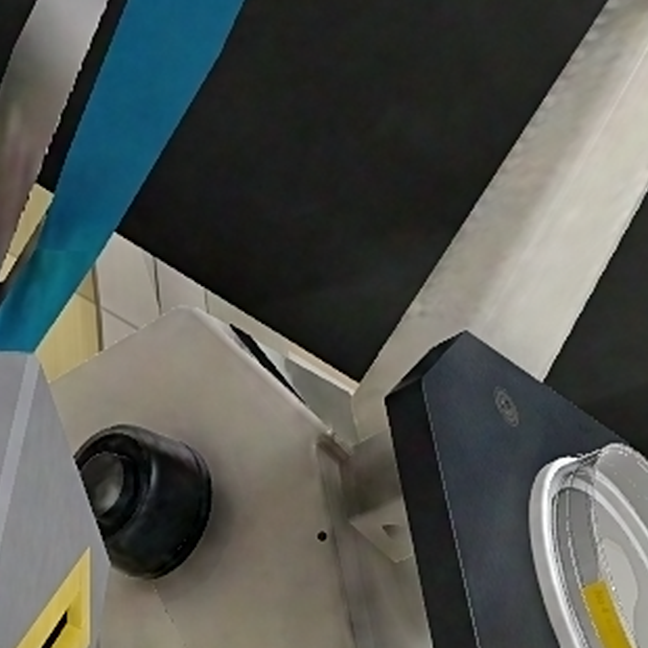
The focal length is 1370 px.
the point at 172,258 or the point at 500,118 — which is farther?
the point at 172,258

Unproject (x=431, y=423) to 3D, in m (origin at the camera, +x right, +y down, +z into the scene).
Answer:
(0.027, 0.025, 0.344)

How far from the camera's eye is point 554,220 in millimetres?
437

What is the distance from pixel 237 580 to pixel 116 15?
0.327m

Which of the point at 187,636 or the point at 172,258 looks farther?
the point at 172,258

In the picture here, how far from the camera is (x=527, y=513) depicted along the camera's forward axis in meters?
0.369

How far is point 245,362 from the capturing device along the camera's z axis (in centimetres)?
45.4

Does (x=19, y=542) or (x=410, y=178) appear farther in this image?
(x=410, y=178)

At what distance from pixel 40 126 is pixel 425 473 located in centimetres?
13.2

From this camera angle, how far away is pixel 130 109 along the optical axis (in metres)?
0.258

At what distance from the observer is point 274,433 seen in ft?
1.425

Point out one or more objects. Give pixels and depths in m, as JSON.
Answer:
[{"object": "petri dish", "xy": [613, 531], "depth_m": 0.360}, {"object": "beige microscope", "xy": [335, 563], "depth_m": 0.402}]

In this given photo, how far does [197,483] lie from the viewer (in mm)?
437

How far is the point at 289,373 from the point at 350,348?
0.381 m

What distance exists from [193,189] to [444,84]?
14.7 centimetres

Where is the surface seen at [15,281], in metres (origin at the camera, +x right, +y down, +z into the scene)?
(-0.063, -0.008, 0.283)

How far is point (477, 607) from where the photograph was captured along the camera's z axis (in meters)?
0.319

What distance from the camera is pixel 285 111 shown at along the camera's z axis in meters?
0.713
